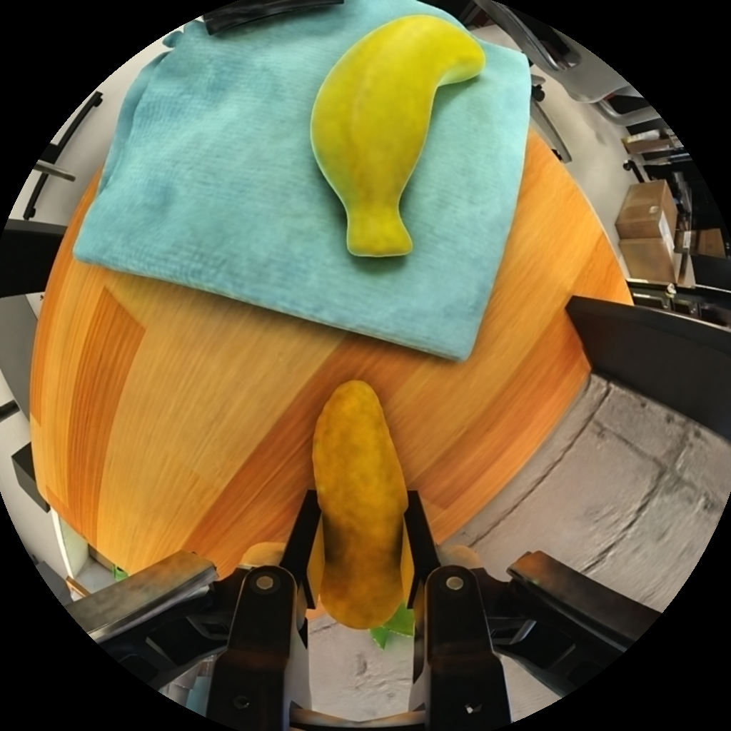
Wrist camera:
Prompt: How far apart are the carton seen at (634,228) and the yellow banana seen at (378,131) in real space, point to point, in cm? Reply in plain English.
Response: The 3D distance between the carton seen at (634,228) and the yellow banana seen at (378,131) comes to 134.0 cm.

Prompt: Could you estimate how far point (444,439) is from the camera, in cm? Reply in plain English.
Response: Point (444,439) is at a depth of 9.9 cm.

Prompt: Which of these is closer to the viewer: the carrot seen at (355,473) or the yellow banana seen at (378,131)? Reply in plain English.
Response: For the carrot seen at (355,473) versus the yellow banana seen at (378,131), closer to the camera is the yellow banana.

Prompt: So how far away from us is the carton seen at (634,228) in this picture, in cm? Reply in plain English.
Response: In this image, the depth of the carton seen at (634,228) is roughly 58.6 cm.

